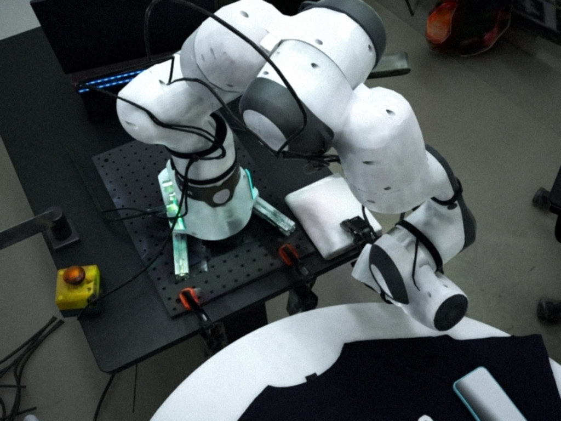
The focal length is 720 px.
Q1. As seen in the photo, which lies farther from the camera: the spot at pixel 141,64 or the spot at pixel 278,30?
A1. spot at pixel 141,64

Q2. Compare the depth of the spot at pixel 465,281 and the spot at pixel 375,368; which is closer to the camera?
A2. spot at pixel 375,368

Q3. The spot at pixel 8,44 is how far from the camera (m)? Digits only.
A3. 1.85

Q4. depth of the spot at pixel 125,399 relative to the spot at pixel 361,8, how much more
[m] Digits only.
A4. 1.18

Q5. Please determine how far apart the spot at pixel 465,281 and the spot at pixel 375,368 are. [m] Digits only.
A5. 1.05

